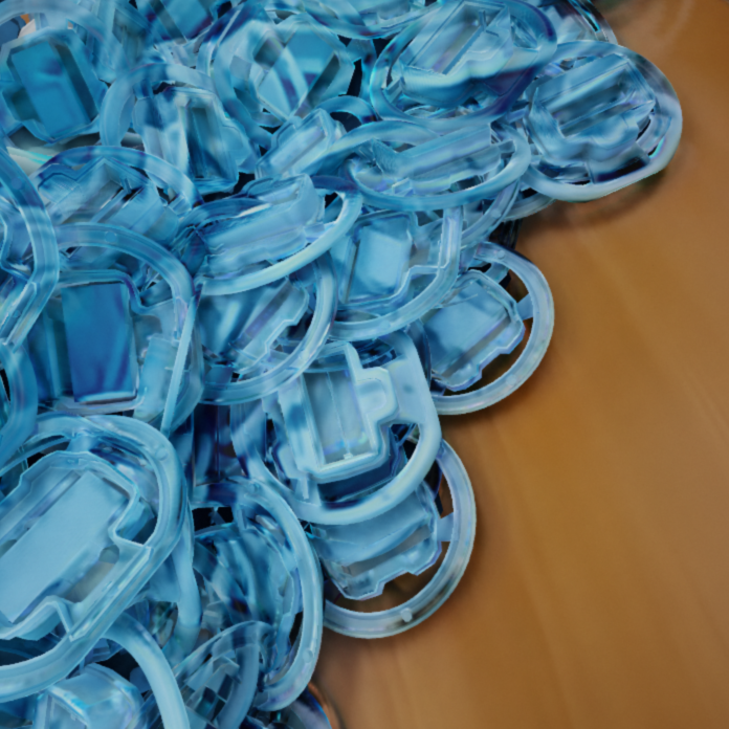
The vector from the point at <444, 195> to the light blue housing at <494, 310> has a length of 6.9 cm.
The light blue housing at <494, 310> appears at a camera distance of 28.8 cm.
From where the picture was taken, the point at <125, 518> is about 19.4 cm away.
The point at <444, 195> lies at roughly 26.0 cm from the camera.
The camera sees the point at <194, 309> at a depth of 23.2 cm.
